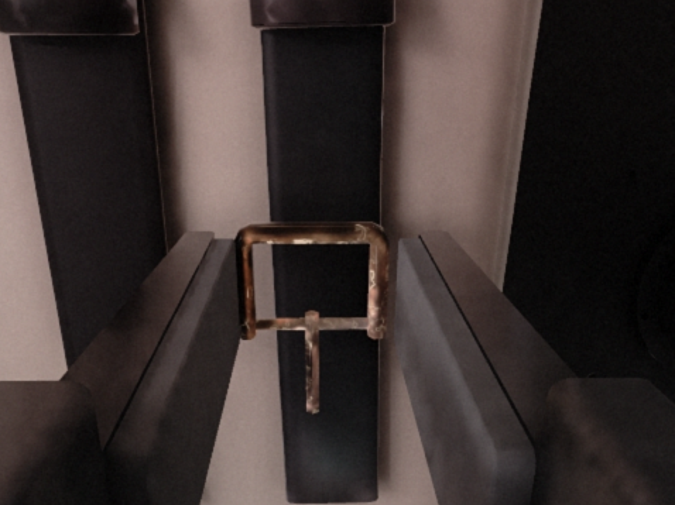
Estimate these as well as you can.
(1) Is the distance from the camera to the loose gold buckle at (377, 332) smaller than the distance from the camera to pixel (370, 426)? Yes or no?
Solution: yes
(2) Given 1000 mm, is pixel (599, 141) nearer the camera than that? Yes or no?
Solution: yes
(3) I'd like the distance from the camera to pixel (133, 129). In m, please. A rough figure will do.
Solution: It's 0.10 m away.
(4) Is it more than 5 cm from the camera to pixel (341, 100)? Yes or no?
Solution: yes
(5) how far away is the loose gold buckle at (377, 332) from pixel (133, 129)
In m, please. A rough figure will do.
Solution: Looks like 0.05 m.
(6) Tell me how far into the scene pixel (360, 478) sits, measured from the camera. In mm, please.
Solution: It's roughly 122 mm from the lens.
